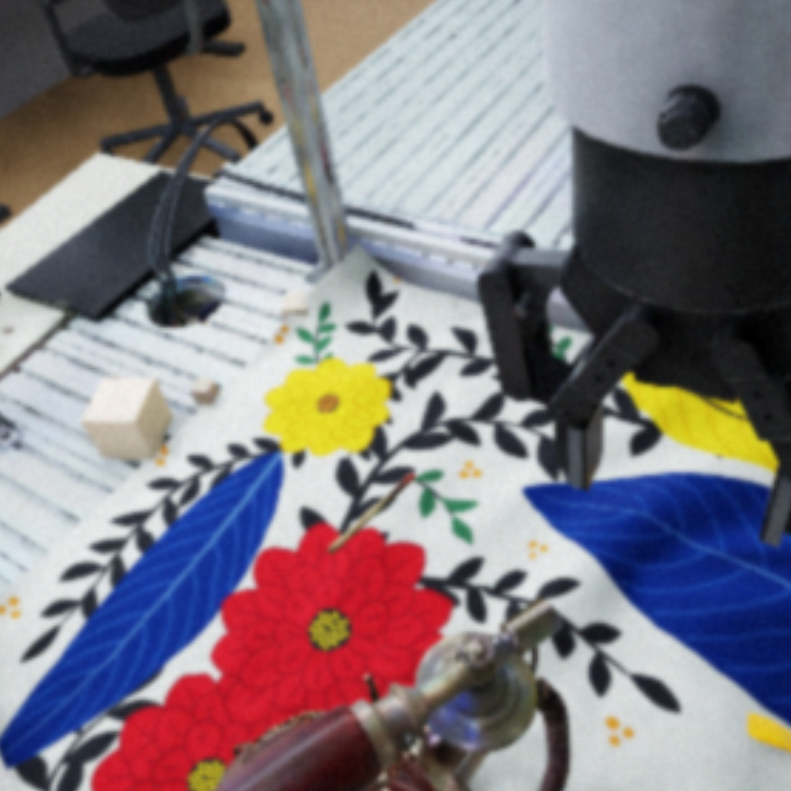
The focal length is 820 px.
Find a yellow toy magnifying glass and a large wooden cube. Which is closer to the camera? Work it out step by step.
Yellow toy magnifying glass: pixel (769, 735), depth ≈ 53.1 cm
Large wooden cube: pixel (129, 419), depth ≈ 77.9 cm
Comparison: 53.1 < 77.9
Answer: yellow toy magnifying glass
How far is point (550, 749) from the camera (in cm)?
49.2
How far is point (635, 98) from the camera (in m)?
0.174
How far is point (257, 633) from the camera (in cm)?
65.3
